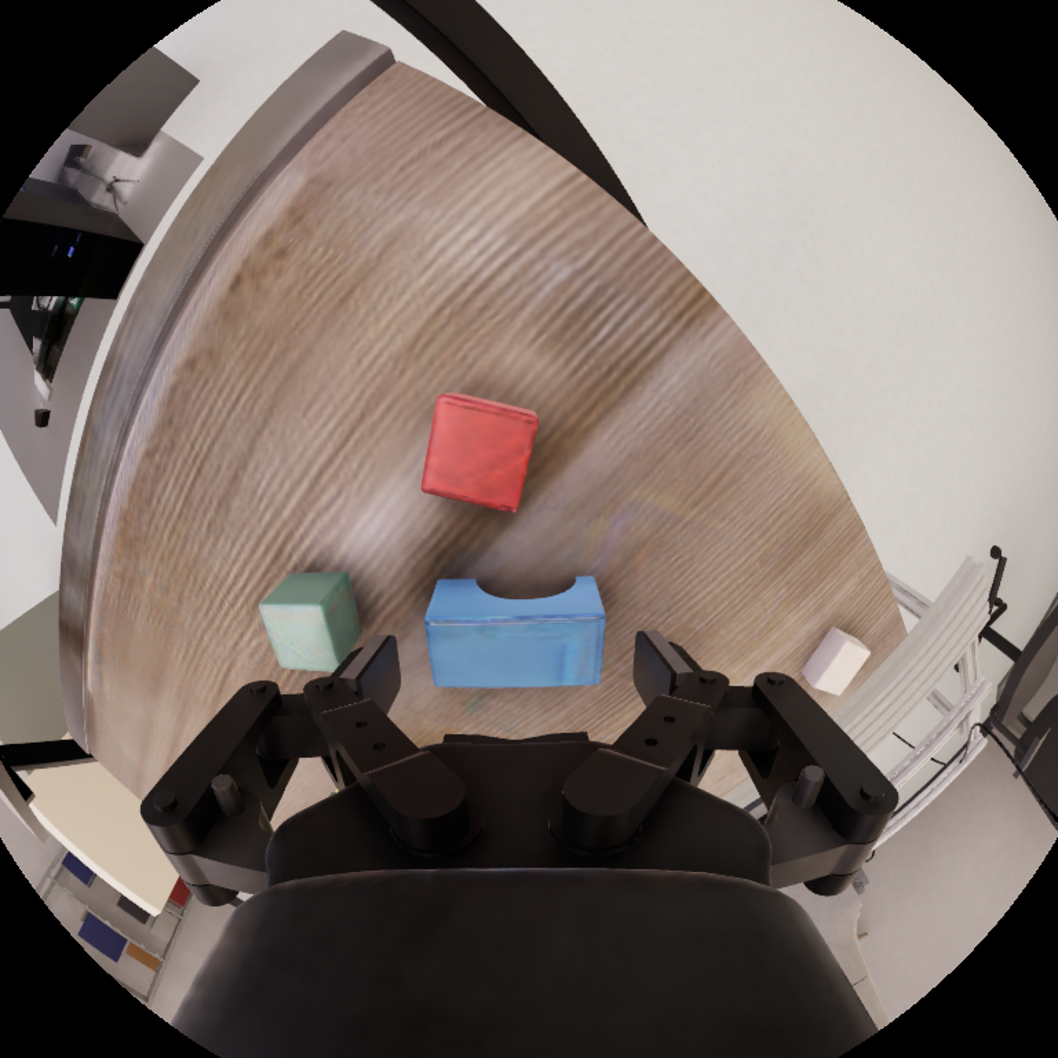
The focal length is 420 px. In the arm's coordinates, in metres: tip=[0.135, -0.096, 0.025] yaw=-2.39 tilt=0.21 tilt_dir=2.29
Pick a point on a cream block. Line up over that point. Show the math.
Cream block: at (830, 655)
Spot straight below the gripper: (516, 647)
Gap right in the image: about 0.159 m
Gap up in the image: about -0.025 m
Image right, in the arm's axes = (cos(yaw), sin(yaw)) = (cos(-2.39), sin(-2.39)) = (-0.731, -0.683)
Image up, in the arm's axes = (-sin(yaw), cos(yaw)) = (0.683, -0.731)
Move = gap right * image right + gap up * image up = 0.159 * (-0.731, -0.683) + (-0.025) * (0.683, -0.731) = (-0.133, -0.090) m
Goal = tip + move = (0.135, -0.096) + (-0.133, -0.090) = (0.002, -0.186) m
Distance to move = sqrt((-0.133)^2 + (-0.090)^2) = 0.161 m
Lined up already (within 0.02 m)? 0.161 >= 0.02, so no
